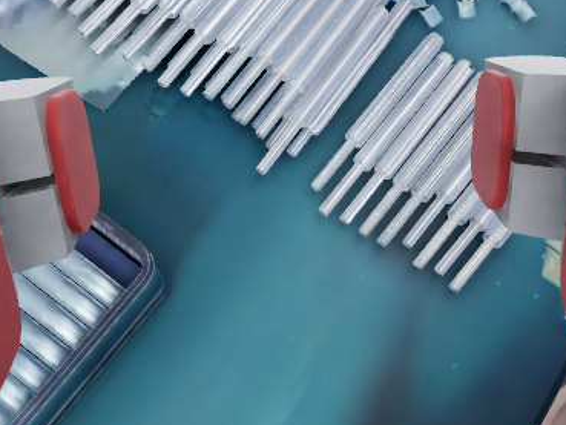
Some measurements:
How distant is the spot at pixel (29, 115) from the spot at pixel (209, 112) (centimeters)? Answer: 22.5 cm
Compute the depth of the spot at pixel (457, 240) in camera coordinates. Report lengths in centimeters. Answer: 31.2 cm
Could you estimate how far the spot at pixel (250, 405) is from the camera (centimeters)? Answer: 28.5 cm
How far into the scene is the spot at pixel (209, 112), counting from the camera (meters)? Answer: 0.327 m
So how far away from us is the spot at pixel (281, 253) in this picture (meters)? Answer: 0.308 m
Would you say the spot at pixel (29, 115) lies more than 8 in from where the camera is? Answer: No
